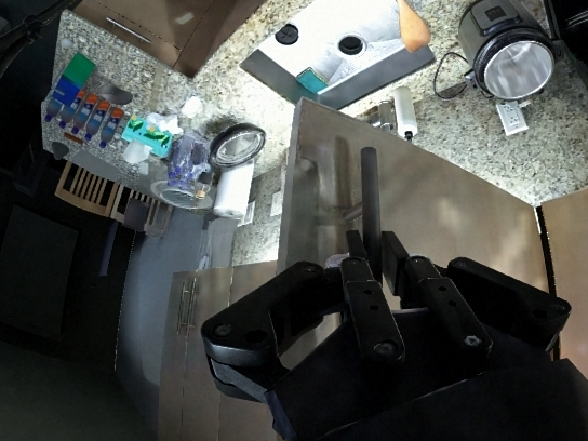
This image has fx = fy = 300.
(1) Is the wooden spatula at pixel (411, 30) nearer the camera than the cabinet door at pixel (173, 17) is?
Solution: Yes.
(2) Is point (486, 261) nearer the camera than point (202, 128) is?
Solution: Yes.
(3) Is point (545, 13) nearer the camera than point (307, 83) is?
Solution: Yes.
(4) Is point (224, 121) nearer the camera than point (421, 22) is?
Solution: No.
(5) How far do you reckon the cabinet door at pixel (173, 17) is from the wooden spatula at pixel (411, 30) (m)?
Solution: 0.93
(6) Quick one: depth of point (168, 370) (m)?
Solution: 1.05
